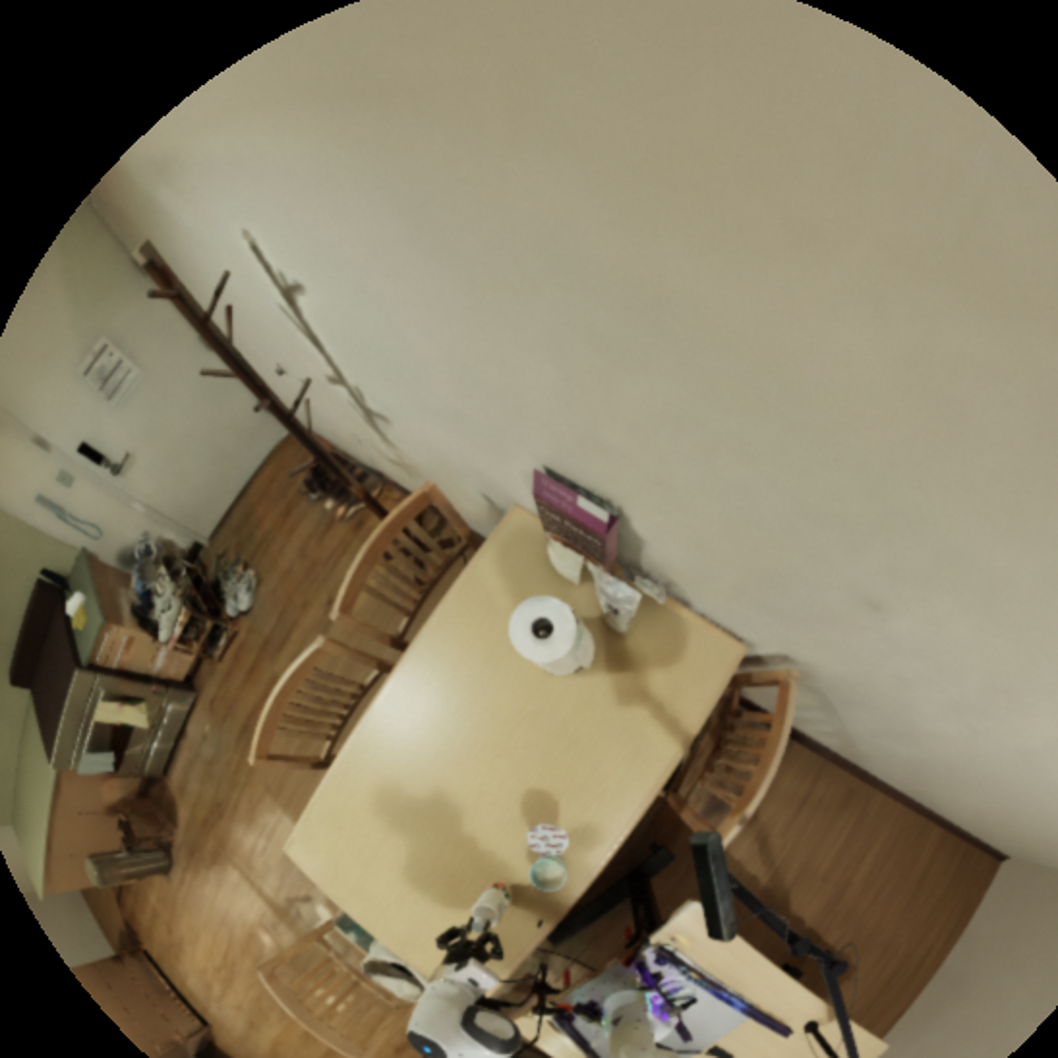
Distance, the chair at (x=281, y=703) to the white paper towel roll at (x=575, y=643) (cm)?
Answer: 88.7 centimetres.
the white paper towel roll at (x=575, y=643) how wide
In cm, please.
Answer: 12.3 centimetres.
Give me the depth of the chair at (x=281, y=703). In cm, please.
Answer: 101.3 centimetres.
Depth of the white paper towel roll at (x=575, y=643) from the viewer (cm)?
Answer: 81.8 centimetres.
